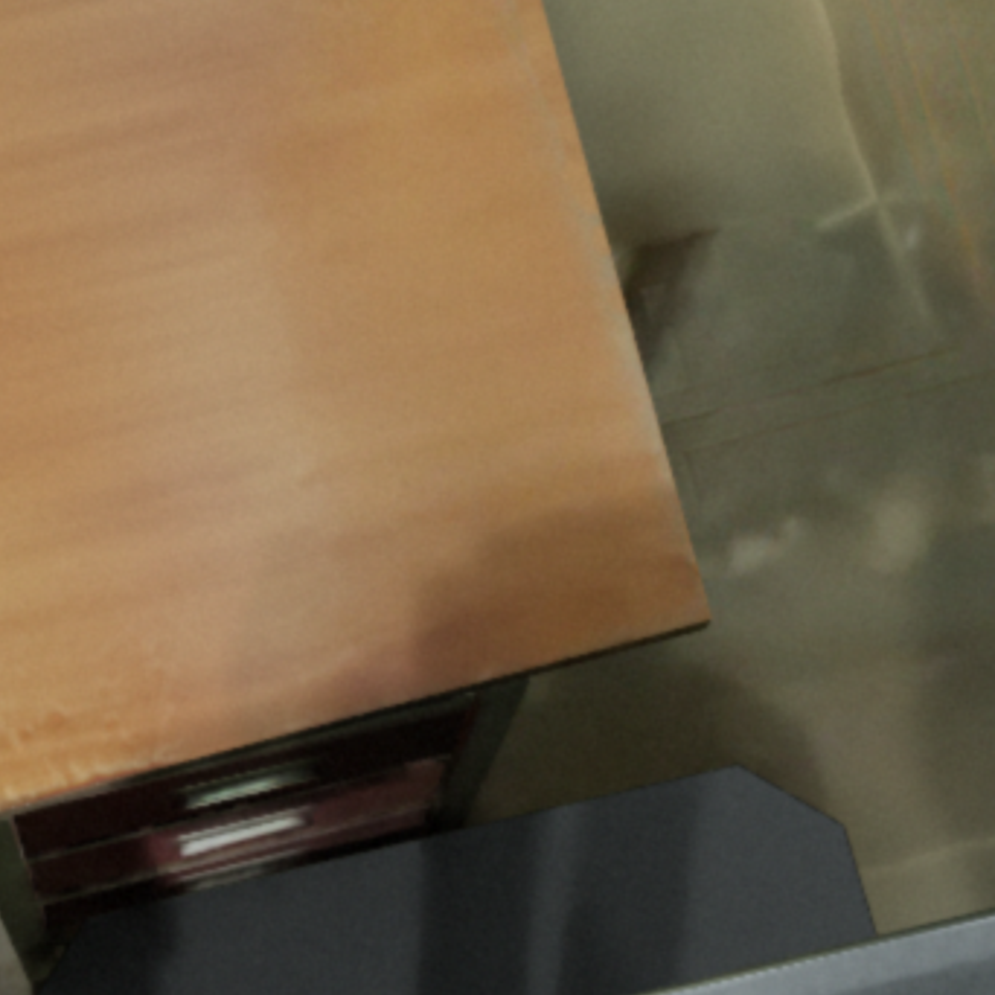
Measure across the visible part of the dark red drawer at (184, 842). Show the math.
True size ≈ 27.9 cm
Opposite edges: (35, 879), (439, 779)
Apparent size = sqrt((439 - 35)^2 + (879 - 779)^2) = 416 px
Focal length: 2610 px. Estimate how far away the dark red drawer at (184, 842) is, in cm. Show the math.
Depth = focal length * true size / apparent size = 2610 * 27.9 / 416 = 175.0 cm
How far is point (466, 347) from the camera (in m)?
1.45
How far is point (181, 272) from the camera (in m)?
1.46
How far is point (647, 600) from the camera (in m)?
1.42
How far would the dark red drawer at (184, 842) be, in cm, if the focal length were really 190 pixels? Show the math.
Depth = focal length * true size / apparent size = 190 * 27.9 / 416 = 12.7 cm
